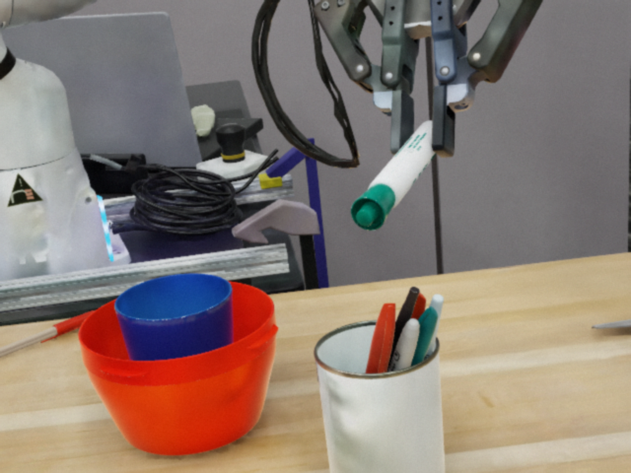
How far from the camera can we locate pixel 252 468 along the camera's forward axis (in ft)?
2.262

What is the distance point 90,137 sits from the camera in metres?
1.592

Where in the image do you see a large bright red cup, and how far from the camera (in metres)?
[170,412], 0.682 metres

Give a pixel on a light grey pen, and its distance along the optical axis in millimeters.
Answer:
(401, 350), 584 millimeters

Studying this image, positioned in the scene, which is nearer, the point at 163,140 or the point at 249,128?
the point at 163,140

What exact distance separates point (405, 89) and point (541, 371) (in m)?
0.277

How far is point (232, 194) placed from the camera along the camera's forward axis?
4.254 feet

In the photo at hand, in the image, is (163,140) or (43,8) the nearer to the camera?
(43,8)

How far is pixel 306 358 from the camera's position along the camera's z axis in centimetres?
83.7

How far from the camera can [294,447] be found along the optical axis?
0.709 m

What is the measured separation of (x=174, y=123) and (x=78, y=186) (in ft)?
1.347

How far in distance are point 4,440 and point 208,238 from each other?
21.15 inches

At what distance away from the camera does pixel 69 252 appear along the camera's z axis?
1139 mm

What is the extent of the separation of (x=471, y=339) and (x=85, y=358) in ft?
1.022

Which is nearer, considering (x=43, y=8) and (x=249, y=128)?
(x=43, y=8)

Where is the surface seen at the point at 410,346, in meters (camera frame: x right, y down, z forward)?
(0.053, 0.061, 0.581)

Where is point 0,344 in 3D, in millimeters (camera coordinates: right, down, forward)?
(-278, 95, 923)

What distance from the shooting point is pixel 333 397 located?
607mm

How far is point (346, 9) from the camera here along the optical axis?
0.617 m
